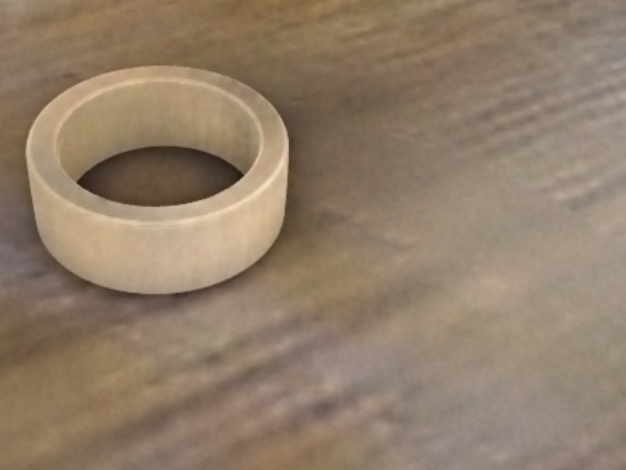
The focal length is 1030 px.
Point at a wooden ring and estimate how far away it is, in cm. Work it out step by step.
Pixel: (109, 249)
Edge pixels: (29, 179), (287, 179)
Span in pixels = 287 − 29 = 258 px
Physical span ≈ 3.9 cm
Distance from the camera = focal length × physical span / span in pixels = 1030 × 3.9 / 258 = 15.6 cm
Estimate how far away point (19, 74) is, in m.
0.20
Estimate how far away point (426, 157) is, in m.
0.19
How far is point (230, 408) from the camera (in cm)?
14.5
